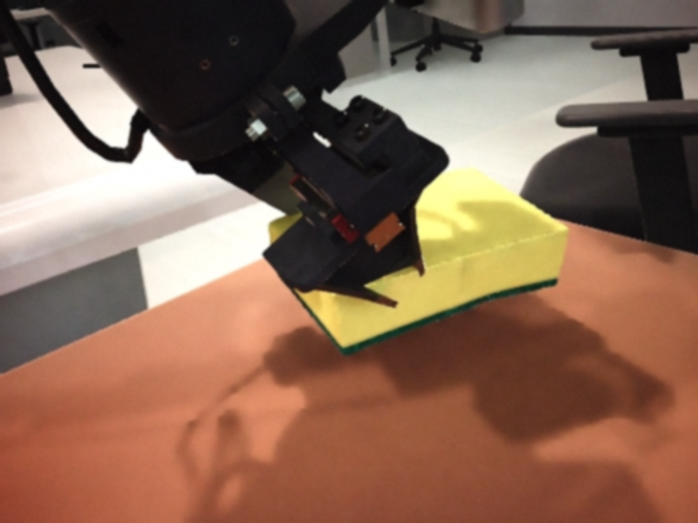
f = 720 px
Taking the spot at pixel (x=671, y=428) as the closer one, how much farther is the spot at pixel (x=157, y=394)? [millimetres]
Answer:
About 66mm.
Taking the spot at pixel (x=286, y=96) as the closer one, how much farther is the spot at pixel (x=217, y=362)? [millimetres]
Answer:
About 125mm.
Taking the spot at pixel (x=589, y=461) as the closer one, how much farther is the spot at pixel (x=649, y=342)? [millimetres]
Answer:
About 57mm.
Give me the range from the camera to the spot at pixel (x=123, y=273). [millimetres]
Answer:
It's about 627mm away.
